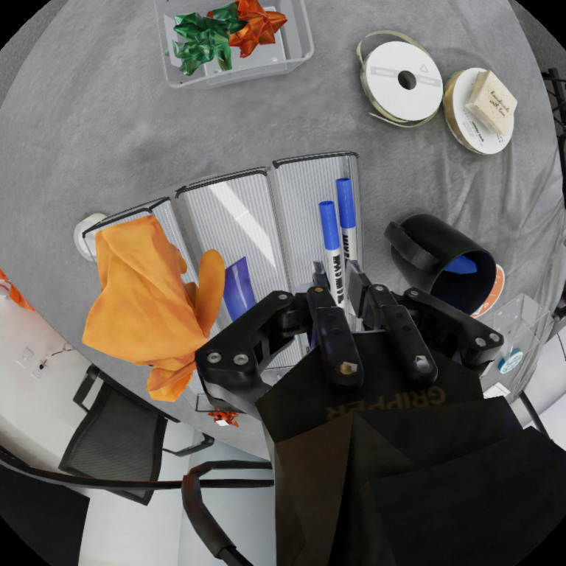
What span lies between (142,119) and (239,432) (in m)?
0.638

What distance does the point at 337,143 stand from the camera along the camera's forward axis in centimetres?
21.4

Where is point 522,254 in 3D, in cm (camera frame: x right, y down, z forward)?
(39.3, -4.7, 28.0)

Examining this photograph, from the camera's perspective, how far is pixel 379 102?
0.174m

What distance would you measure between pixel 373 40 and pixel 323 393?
0.286 m

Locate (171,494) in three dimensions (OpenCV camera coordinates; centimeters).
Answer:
(-77.8, 147.6, 119.5)

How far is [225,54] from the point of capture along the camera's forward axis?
129 mm

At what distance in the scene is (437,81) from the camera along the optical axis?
0.154m

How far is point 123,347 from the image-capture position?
159 millimetres

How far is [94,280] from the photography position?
0.950 feet

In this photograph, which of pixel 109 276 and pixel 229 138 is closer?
pixel 109 276

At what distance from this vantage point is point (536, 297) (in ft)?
1.103

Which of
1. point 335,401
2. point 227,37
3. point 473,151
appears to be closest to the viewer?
point 335,401

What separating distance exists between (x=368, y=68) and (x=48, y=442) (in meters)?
1.826

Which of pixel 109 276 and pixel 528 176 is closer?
pixel 109 276

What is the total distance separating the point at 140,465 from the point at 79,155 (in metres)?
1.222

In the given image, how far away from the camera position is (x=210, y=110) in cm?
19.2
